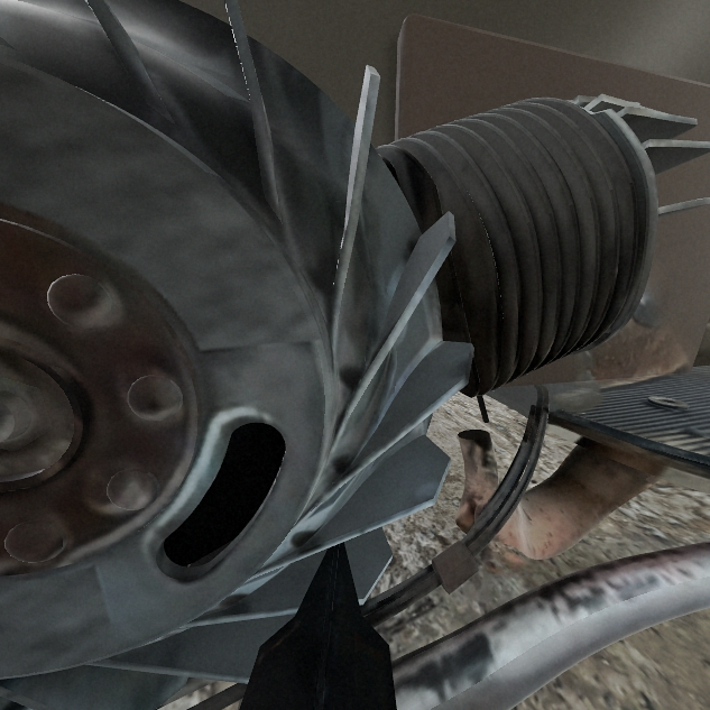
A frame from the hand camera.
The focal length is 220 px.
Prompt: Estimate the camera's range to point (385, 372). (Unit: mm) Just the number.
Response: 62

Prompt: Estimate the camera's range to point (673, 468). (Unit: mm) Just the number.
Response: 128

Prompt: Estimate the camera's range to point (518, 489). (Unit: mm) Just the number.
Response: 113

